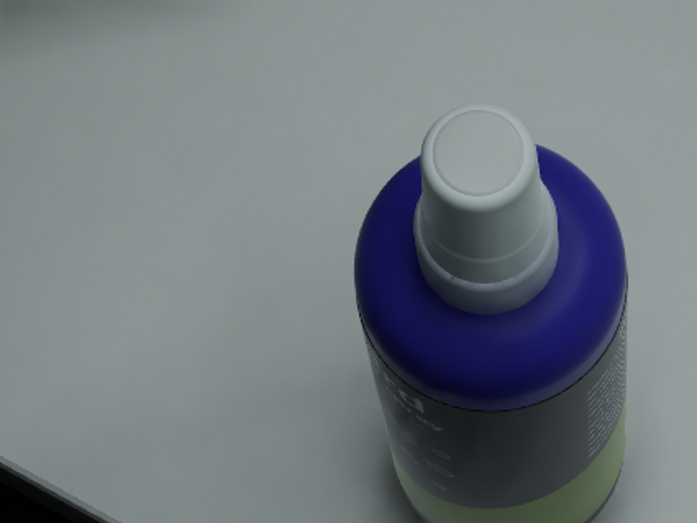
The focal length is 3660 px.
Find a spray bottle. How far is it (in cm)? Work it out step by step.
Pixel: (546, 428)
Endpoints: (370, 365), (626, 340)
Apparent size = sqrt((626 - 370)^2 + (365 - 340)^2) = 257 px
True size: about 4.7 cm
Depth = focal length * true size / apparent size = 3660 * 4.7 / 257 = 66.9 cm
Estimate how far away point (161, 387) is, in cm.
79.1
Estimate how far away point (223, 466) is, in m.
0.79
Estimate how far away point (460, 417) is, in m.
0.67
